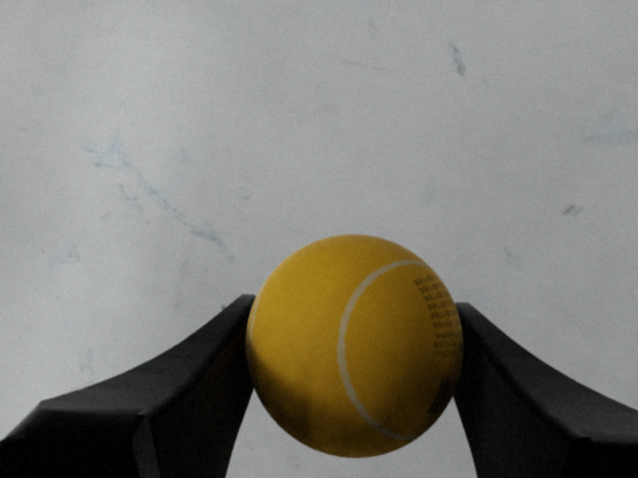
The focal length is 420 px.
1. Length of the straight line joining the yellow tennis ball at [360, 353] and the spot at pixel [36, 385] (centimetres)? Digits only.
24.6
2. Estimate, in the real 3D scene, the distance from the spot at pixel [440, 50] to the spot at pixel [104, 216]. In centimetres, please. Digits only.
21.2
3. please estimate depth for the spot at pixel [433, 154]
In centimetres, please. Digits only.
22.9
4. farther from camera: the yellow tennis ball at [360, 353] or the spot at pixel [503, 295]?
spot at pixel [503, 295]
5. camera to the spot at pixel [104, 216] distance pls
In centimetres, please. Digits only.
24.3
